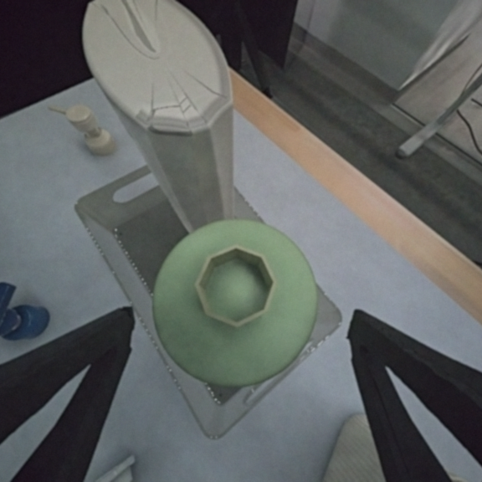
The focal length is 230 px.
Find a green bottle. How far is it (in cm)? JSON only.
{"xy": [252, 327], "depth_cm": 9.5}
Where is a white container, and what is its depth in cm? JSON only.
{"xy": [165, 69], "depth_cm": 9.9}
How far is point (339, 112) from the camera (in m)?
1.246
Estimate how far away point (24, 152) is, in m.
0.334
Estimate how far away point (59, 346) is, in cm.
6.0
